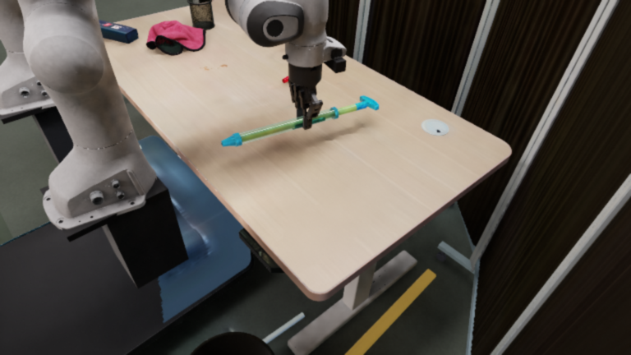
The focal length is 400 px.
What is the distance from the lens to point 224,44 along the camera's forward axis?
56.12 inches

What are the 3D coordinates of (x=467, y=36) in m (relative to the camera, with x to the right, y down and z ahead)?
(0.541, -0.500, 1.423)

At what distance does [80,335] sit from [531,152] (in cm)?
134.9

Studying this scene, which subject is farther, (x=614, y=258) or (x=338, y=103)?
(x=338, y=103)

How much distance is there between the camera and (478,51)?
142.5 centimetres

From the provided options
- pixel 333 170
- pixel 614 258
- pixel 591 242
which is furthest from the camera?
pixel 333 170

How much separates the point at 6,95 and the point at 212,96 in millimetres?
517

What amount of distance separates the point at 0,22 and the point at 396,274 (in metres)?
1.368

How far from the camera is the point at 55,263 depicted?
51.20 inches

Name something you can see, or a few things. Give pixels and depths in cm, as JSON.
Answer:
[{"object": "dark blue glasses case", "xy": [126, 33], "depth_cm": 137.3}]

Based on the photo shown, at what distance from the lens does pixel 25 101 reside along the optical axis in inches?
42.20

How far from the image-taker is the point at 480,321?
3.741 ft

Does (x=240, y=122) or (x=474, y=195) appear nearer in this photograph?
(x=240, y=122)

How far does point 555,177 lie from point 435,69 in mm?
829

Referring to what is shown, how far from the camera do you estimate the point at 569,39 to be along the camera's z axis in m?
0.934

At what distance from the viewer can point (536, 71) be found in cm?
106.2

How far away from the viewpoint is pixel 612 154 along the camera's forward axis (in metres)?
0.631

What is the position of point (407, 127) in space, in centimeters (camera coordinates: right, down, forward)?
(25.3, -13.6, 109.7)
